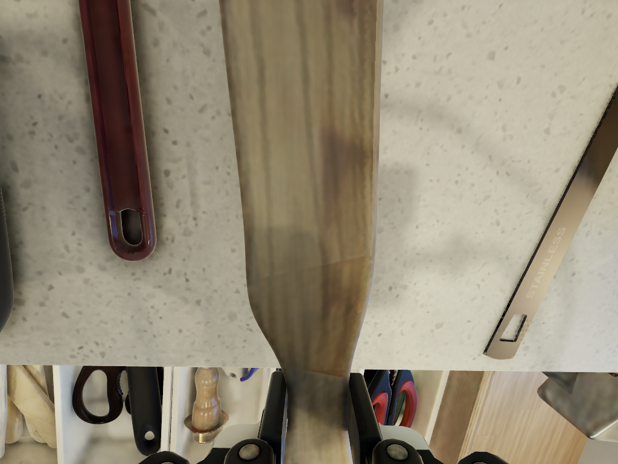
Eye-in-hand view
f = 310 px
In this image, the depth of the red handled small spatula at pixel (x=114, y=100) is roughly 0.128 meters.
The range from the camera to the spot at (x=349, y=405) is 0.110 meters.
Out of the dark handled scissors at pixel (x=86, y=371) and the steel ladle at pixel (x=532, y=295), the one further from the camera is the dark handled scissors.
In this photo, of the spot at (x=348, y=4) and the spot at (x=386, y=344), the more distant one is the spot at (x=386, y=344).
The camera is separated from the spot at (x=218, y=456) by 0.081 meters.
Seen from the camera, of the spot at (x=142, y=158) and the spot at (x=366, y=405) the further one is the spot at (x=142, y=158).
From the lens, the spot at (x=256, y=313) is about 0.099 meters away.
